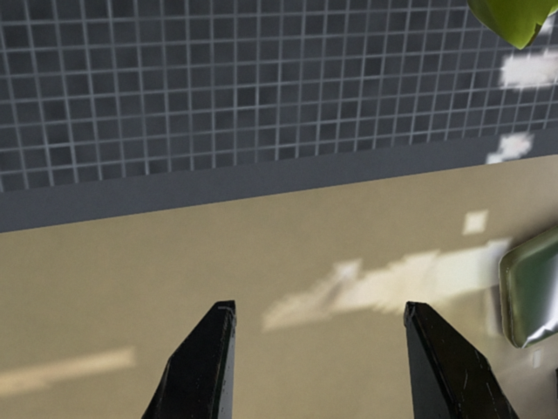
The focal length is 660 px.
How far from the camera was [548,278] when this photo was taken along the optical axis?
39.0cm

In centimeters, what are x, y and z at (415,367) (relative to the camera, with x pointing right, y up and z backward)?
(2.3, -2.7, -11.3)

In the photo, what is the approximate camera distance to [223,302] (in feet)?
0.39

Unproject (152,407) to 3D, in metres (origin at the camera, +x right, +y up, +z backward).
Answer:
(-0.019, -0.029, -0.098)

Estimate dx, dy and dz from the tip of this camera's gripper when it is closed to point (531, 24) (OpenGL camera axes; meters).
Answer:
(0.070, 0.075, -0.083)

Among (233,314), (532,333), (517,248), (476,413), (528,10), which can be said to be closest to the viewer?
(476,413)

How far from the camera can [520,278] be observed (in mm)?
382

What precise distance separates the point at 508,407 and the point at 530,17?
151 millimetres

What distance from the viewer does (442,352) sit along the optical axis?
0.340ft

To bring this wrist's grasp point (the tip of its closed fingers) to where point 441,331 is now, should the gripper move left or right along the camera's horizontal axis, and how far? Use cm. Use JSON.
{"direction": "right", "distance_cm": 1.9}

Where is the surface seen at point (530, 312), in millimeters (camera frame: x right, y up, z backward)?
(152, -62, -399)

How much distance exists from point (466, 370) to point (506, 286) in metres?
0.30

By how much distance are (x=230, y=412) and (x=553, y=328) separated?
1.161ft

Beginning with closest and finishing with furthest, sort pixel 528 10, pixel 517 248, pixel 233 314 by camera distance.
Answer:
pixel 233 314
pixel 528 10
pixel 517 248

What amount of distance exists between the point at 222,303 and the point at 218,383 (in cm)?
2.3

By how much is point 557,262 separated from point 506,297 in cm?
3.6

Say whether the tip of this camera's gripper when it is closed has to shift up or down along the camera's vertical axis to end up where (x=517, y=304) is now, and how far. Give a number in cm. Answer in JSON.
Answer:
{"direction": "down", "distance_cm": 3.8}

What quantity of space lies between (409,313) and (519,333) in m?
0.32

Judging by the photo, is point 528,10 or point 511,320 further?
point 511,320

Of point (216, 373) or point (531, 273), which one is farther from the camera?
point (531, 273)

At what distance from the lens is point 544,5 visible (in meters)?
0.20

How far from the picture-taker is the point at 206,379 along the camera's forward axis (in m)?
0.10

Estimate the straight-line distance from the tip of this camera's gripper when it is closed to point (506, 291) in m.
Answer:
0.29

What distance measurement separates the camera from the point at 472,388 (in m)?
0.10

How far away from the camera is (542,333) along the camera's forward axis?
41.3 cm

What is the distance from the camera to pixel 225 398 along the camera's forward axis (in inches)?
4.00

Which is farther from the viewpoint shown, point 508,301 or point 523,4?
point 508,301
